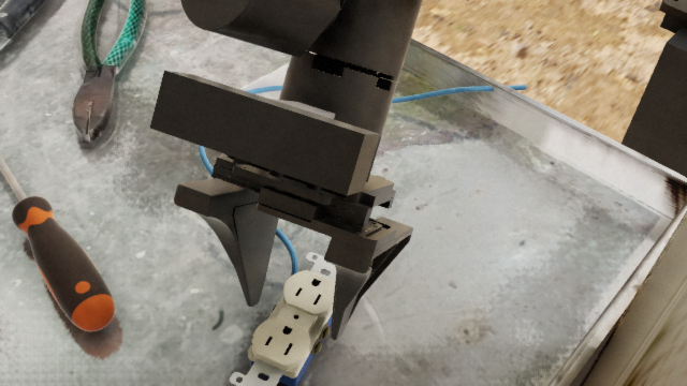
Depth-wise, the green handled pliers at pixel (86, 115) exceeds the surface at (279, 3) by 264 mm.
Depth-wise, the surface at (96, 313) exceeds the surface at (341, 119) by 78 mm.
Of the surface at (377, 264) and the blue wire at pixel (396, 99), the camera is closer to the surface at (377, 264).
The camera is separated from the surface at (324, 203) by 347 mm.
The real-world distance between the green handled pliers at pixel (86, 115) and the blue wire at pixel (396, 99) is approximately 246 mm.
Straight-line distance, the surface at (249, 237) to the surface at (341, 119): 98 mm.
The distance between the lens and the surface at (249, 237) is 423 mm.
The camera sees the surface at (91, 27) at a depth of 660 mm.
